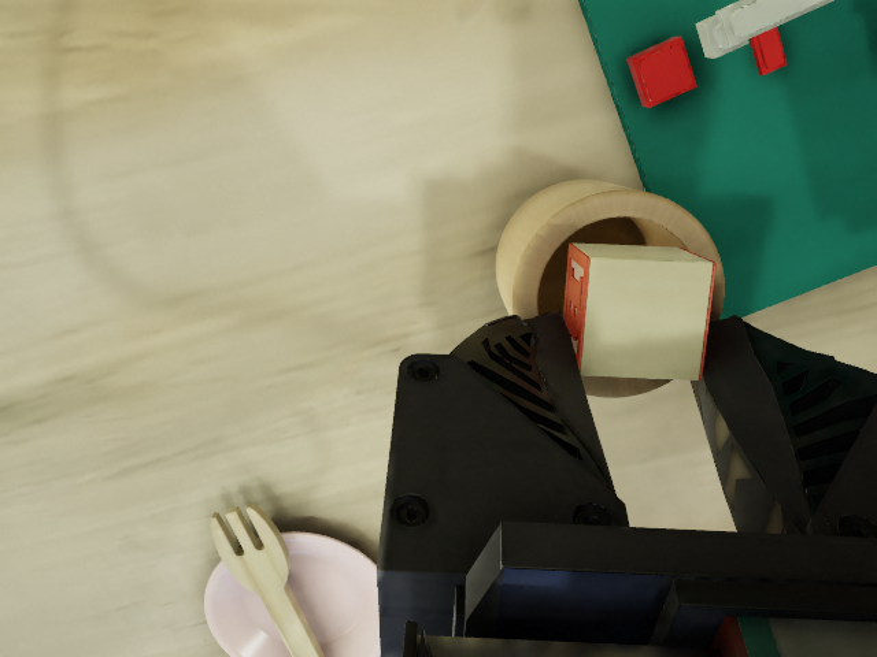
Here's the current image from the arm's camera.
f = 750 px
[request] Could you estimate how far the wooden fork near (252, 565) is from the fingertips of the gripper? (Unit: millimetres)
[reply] 182
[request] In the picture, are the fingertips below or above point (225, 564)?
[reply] above
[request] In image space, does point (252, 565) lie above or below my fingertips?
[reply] below
